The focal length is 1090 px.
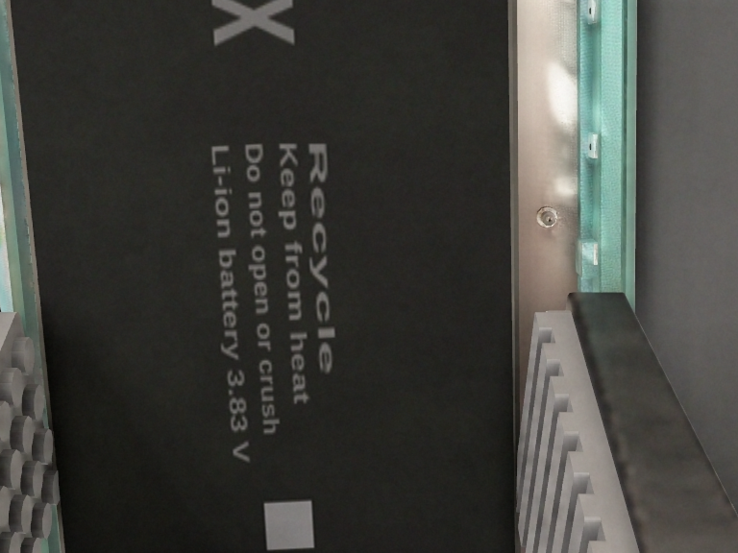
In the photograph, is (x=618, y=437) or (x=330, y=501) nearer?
(x=618, y=437)

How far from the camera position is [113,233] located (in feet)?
0.315

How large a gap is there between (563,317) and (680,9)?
0.052 metres

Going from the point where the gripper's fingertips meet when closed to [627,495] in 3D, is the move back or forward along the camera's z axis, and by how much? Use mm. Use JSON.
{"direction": "back", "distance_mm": 24}

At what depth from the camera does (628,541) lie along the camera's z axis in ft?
0.234

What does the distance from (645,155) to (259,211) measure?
5.4cm

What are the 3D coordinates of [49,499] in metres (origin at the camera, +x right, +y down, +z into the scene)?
(-0.029, 0.020, 0.098)

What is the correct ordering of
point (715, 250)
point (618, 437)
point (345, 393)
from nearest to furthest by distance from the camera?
point (618, 437) → point (345, 393) → point (715, 250)

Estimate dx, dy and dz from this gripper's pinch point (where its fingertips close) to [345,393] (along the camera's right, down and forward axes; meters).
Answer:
(0.005, -0.001, 0.001)

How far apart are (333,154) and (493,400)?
2.7 centimetres

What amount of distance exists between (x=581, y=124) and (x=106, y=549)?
69 millimetres

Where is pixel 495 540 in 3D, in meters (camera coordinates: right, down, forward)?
(0.012, 0.025, 0.102)

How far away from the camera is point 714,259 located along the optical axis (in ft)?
0.432

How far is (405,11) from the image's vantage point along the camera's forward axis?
0.093 meters

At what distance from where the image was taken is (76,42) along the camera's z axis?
9.3 centimetres

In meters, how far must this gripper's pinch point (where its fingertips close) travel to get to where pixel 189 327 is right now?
0.011

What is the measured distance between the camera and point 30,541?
9.2 cm

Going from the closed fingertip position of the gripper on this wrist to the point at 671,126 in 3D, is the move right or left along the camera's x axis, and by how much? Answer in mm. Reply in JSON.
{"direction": "right", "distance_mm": 43}

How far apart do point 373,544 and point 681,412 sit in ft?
0.113

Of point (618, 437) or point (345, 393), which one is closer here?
point (618, 437)

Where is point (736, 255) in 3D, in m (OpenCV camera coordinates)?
(0.044, -0.002, 0.132)

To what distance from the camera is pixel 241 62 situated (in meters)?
0.094

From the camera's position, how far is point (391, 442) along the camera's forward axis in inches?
3.94

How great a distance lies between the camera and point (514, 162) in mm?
96

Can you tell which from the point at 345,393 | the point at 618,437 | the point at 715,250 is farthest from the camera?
the point at 715,250

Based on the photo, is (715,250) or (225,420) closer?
(225,420)
